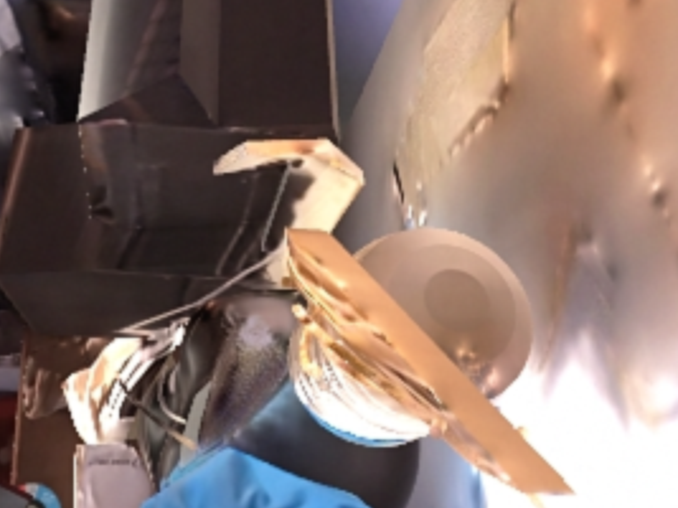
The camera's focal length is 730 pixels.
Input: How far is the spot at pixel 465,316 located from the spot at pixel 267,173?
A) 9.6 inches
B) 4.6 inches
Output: A) 9.6 inches
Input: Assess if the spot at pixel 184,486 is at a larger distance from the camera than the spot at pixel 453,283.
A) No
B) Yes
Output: B) Yes
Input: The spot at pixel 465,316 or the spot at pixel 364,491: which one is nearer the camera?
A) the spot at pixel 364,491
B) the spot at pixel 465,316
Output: B) the spot at pixel 465,316
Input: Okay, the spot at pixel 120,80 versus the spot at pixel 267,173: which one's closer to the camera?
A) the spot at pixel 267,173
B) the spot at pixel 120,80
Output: B) the spot at pixel 120,80
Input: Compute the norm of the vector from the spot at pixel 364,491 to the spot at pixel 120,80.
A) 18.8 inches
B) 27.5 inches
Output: A) 18.8 inches
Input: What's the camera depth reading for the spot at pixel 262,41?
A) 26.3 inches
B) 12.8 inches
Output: A) 26.3 inches
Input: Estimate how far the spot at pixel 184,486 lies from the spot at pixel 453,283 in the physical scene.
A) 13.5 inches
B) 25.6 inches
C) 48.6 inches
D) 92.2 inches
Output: A) 13.5 inches
